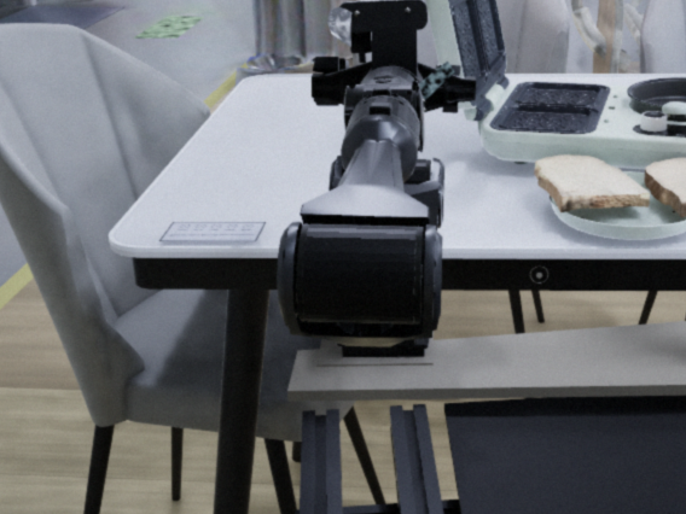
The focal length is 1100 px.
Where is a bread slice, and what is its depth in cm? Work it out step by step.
Location: (602, 181)
Edge pixels: (538, 184), (632, 179)
Size in pixels = √((632 - 538)² + (184 - 179)²) = 94 px
True size ≈ 11.0 cm
Distance = focal length · true size / size in pixels = 1100 · 11.0 / 94 = 128.7 cm
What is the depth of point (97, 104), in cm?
166.5
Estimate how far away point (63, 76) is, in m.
1.63
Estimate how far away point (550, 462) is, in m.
0.85
